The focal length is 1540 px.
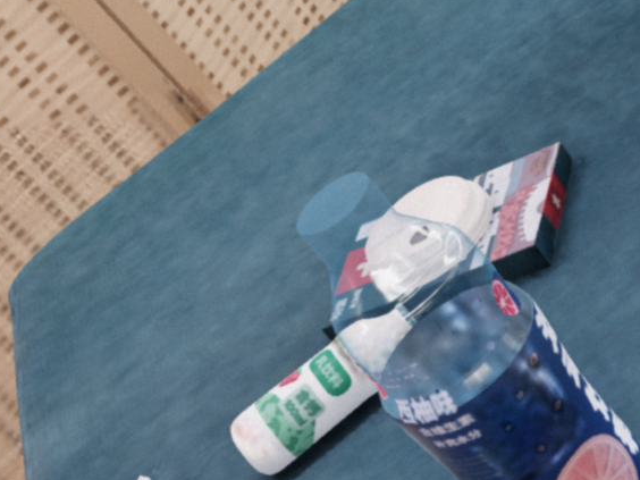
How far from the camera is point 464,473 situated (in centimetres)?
61.1

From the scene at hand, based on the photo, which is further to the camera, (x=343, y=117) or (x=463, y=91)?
(x=343, y=117)

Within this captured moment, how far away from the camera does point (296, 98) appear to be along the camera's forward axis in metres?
1.257

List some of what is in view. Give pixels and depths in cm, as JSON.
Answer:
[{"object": "blue bottle", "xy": [441, 317], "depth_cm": 57.0}]

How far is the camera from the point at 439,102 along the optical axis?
1.077 m

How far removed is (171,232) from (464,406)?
65.8 centimetres

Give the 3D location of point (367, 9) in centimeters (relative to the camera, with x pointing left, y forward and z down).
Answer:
(-4.0, 130.7, -19.6)

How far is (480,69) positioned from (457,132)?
72 mm

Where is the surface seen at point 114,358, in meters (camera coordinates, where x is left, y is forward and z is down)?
(0.148, 1.105, 0.085)

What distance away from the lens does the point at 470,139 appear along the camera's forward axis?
100.6 cm

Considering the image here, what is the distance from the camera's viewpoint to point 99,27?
4.925 feet

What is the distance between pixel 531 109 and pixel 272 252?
210 millimetres

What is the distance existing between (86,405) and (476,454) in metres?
0.528

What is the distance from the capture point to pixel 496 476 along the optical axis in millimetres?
604

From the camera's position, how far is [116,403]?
1047 millimetres

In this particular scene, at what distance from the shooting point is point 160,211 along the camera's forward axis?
126.1cm

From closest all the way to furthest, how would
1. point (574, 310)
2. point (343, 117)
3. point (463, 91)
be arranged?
point (574, 310)
point (463, 91)
point (343, 117)
